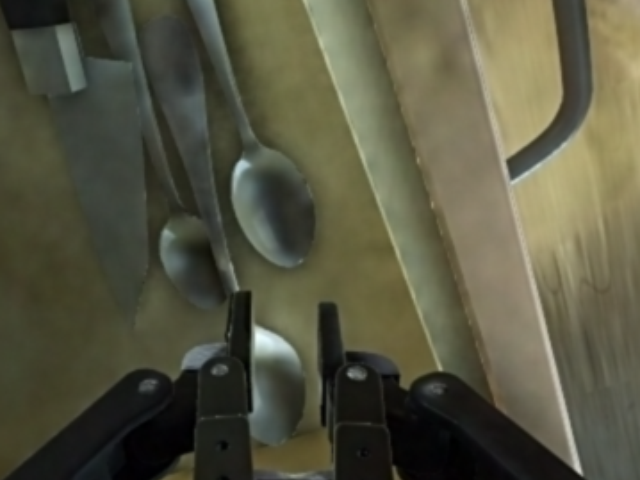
Going straight from the black handled knife at [106, 166] to the small silver utensil at [186, 266] covers 2.2in.
Going straight from the spot at pixel [141, 27] to the silver spoon at [257, 181] covers 2.8in.
Going straight from the spot at pixel [393, 354] to the spot at pixel [282, 132] covers 4.8in.
